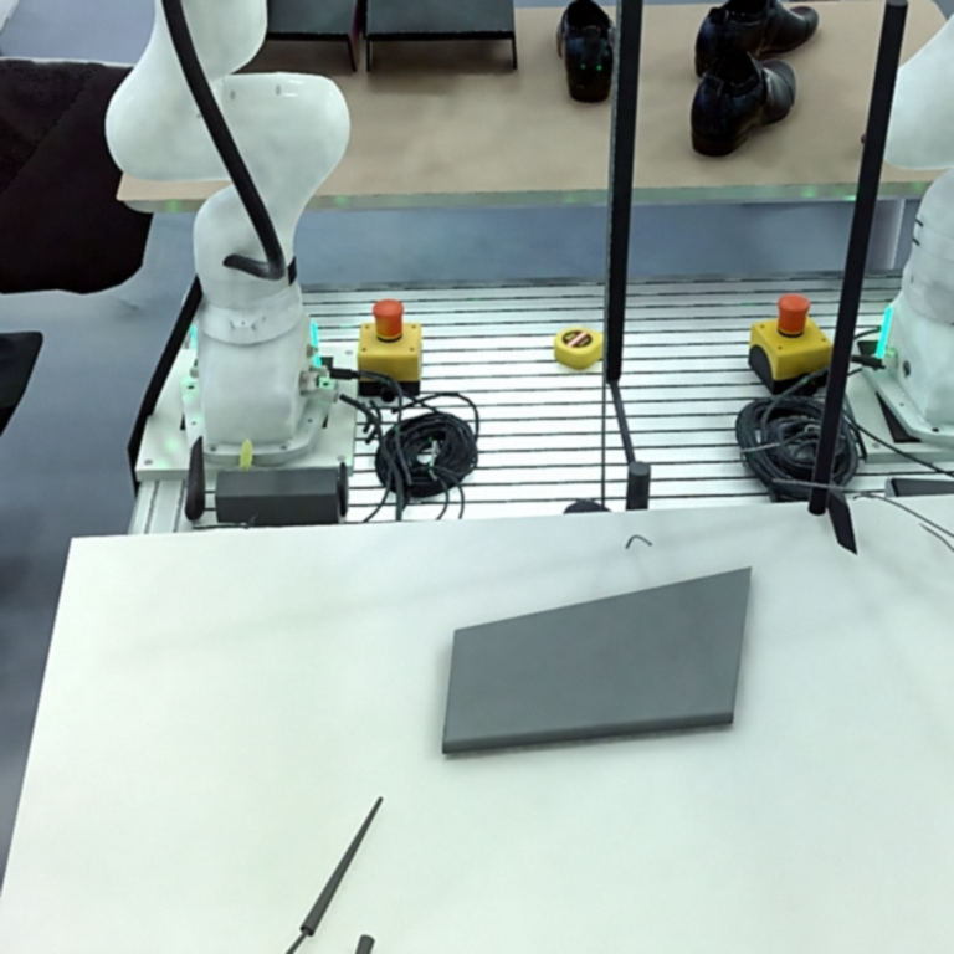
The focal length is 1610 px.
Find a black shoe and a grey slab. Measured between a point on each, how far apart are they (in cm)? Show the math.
Black shoe: at (724, 93), depth ~ 208.5 cm
Grey slab: at (491, 695), depth ~ 137.2 cm
Difference across the image ~ 74.8 cm
Depth difference = 208.5 - 137.2 = 71.3 cm
Distance = sqrt(difference across the image**2 + depth difference**2) = sqrt(74.8**2 + 71.3**2) = 103.3 cm
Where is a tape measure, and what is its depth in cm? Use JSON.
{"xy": [580, 349], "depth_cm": 197.5}
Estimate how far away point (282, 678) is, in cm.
141.2
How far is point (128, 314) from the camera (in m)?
3.49
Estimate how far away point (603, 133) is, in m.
2.19
